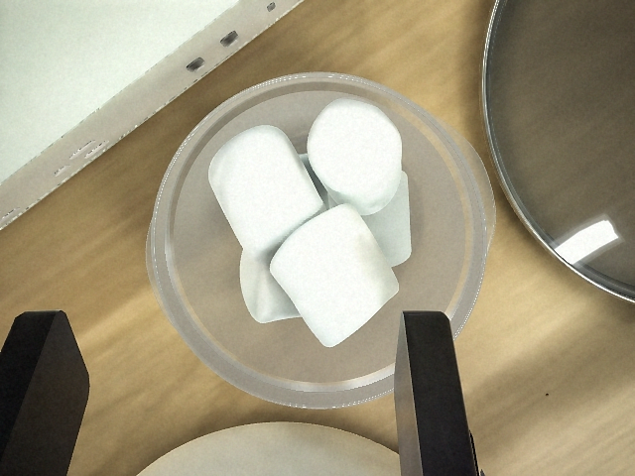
How far does the camera sit from the marshmallow at (348, 289)? Use m. A rough figure will do. Number only.

0.18

What's farther from the viewpoint: pixel (420, 363) or pixel (313, 132)?

pixel (313, 132)

What's the range from the camera to pixel (60, 62)? Use m. A rough figure will do. Number only.

0.19

